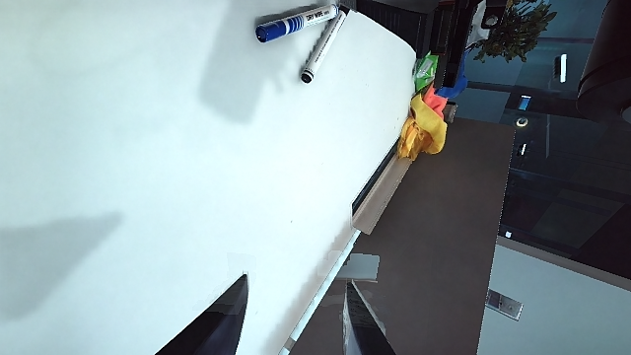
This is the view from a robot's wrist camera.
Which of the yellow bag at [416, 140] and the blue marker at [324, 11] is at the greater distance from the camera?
yellow bag
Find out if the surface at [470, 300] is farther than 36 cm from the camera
yes
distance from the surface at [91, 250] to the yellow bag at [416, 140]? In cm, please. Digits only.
88.1
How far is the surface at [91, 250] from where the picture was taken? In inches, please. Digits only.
7.3
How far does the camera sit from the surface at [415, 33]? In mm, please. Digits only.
166
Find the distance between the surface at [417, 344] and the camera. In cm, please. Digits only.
51.3
